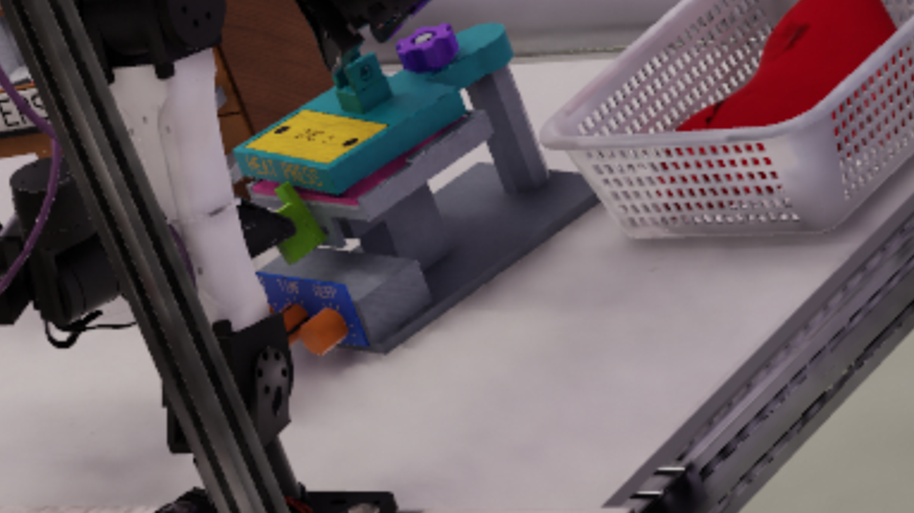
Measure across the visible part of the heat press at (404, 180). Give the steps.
Actual size ≈ 19.6 cm
Edge pixels: (334, 82), (480, 288)
Size in pixels = √((480 − 334)² + (288 − 82)²) = 252 px
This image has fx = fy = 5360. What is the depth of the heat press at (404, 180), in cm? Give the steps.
Distance = focal length × actual size / size in pixels = 5360 × 19.6 / 252 = 416.9 cm
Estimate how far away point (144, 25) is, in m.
3.653
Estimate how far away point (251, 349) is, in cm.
370.4
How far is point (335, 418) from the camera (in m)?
3.938
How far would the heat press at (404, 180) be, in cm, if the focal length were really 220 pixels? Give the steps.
Distance = focal length × actual size / size in pixels = 220 × 19.6 / 252 = 17.1 cm
